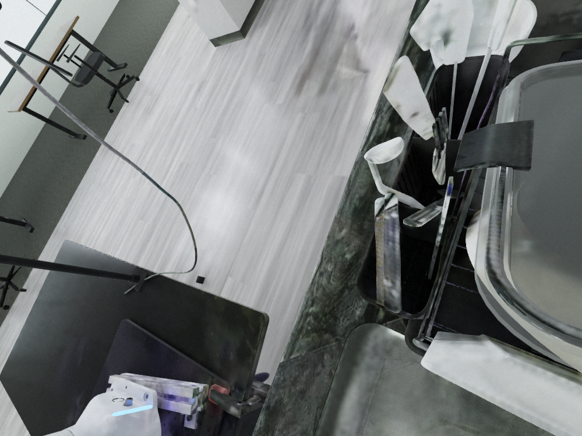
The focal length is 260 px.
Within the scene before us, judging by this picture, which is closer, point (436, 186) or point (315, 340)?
point (436, 186)

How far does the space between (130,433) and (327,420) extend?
37.8 cm

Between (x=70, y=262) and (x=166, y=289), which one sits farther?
(x=70, y=262)

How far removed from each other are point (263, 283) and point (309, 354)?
1.140 metres

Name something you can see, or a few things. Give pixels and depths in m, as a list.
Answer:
- white rectangular slab (495, 376): 0.119 m
- white utensil (401, 80): 0.152 m
- white scoop (392, 148): 0.172 m

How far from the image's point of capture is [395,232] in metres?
0.227

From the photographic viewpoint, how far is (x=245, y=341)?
0.572m

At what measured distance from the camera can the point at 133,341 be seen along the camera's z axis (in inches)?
28.65

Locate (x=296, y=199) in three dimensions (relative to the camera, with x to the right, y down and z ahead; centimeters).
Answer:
(3.4, -11.5, 158.8)

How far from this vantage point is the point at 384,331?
471 mm

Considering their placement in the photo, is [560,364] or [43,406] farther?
[43,406]

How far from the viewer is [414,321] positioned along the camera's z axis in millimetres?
300

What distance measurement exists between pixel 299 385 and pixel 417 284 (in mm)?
230

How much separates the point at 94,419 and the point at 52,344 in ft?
2.324

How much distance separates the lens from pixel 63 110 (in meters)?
0.257

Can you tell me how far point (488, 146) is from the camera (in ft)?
0.571

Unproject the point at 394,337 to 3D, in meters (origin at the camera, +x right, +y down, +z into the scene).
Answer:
(0.187, 0.217, 0.464)

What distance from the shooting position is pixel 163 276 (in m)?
0.782
